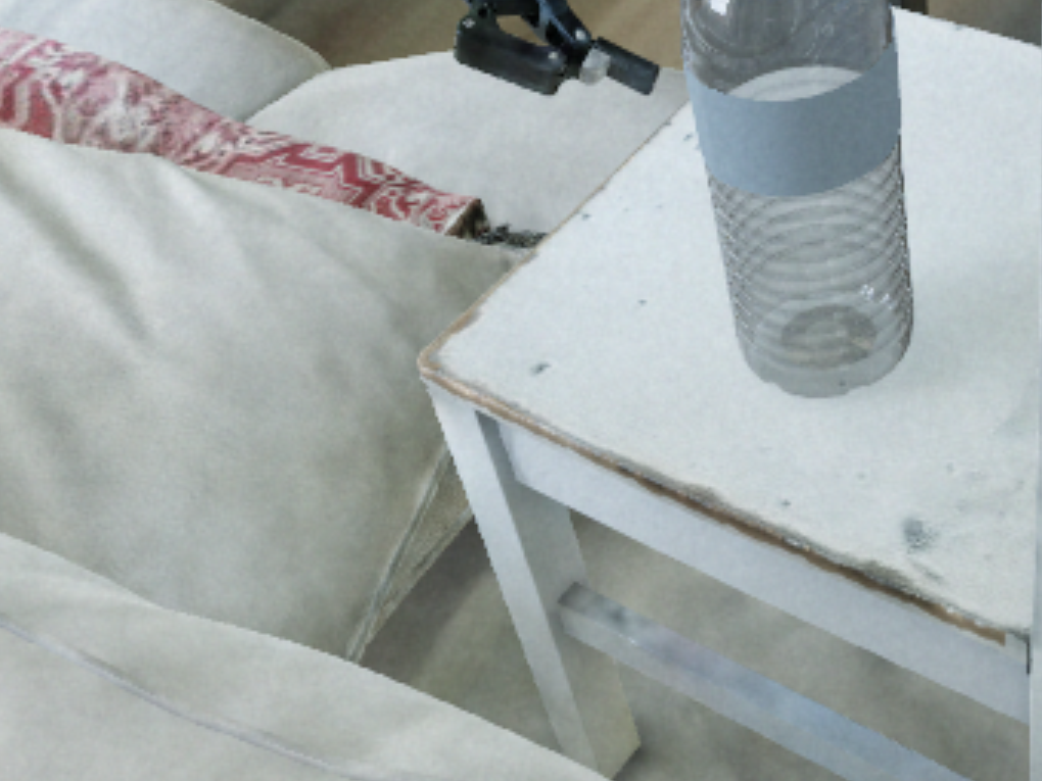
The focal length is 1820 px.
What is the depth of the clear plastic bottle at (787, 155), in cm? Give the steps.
Real size ≈ 6.2 cm
Edges: (705, 172), (900, 134)
Size in pixels = √((900 − 705)² + (172 − 134)²) = 199 px
Depth = focal length × real size ÷ size in pixels = 1820 × 6.2 ÷ 199 = 56.7 cm
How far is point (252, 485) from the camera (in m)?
0.829
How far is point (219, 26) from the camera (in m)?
1.447
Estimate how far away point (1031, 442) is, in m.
0.611
